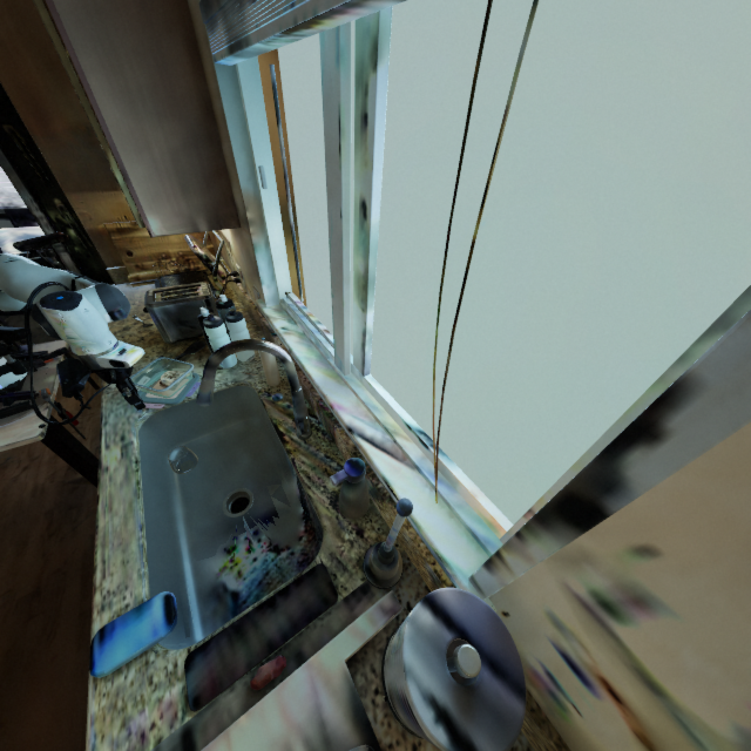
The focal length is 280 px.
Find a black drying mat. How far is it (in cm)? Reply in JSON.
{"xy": [310, 594], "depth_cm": 62.6}
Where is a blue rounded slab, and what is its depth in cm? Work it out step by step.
Location: (124, 638)
Edge pixels: (120, 616), (143, 652)
Size in the image = √((143 - 120)² + (652 - 616)²) = 43 px
True size ≈ 8.9 cm
Distance from the camera = focal length · true size / size in the image = 280 · 8.9 / 43 = 58.0 cm
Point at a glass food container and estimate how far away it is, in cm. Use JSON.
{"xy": [147, 383], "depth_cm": 105.9}
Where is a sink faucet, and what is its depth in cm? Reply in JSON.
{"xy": [218, 356], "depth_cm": 64.2}
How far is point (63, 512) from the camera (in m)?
1.56
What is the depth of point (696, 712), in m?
0.25
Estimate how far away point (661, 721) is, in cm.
28.5
